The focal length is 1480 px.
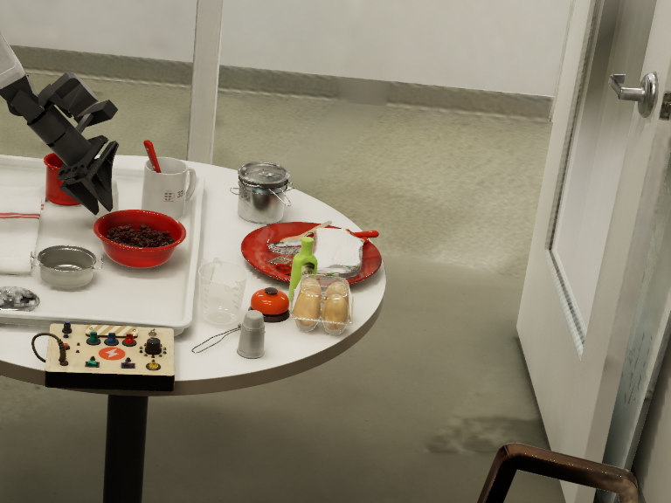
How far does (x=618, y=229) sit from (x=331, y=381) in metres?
0.968

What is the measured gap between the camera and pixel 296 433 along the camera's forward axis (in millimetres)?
3542

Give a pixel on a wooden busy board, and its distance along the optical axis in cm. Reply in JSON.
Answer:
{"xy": [93, 345], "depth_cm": 229.2}

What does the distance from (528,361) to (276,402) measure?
725mm

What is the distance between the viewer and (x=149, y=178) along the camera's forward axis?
2758 millimetres

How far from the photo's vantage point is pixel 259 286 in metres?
2.596

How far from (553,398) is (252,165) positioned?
3.749 ft

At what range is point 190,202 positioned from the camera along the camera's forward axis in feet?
9.440

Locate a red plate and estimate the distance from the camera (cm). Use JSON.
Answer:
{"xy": [259, 250], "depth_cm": 269.9}

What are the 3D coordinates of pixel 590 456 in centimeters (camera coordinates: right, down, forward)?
(56.0, 45.0, 325.3)

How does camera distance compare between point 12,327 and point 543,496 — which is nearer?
point 12,327

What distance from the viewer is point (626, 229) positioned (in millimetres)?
3070

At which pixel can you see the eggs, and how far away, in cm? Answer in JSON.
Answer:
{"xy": [333, 311], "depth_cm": 243.5}

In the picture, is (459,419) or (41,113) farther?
(459,419)

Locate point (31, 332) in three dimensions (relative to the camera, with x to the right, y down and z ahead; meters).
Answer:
(-0.485, 0.129, 2.366)

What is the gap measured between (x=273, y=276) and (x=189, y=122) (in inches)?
53.32

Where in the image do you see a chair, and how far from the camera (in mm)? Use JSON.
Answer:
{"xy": [502, 476], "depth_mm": 2424}

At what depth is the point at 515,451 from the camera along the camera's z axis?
2415 mm

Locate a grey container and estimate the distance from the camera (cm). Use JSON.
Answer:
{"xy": [254, 321], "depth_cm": 234.3}

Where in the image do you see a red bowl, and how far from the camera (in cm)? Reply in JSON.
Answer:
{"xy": [173, 226], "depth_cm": 266.1}

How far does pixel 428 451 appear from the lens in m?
3.535

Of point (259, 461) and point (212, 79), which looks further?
point (212, 79)

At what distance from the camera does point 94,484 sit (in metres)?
3.268
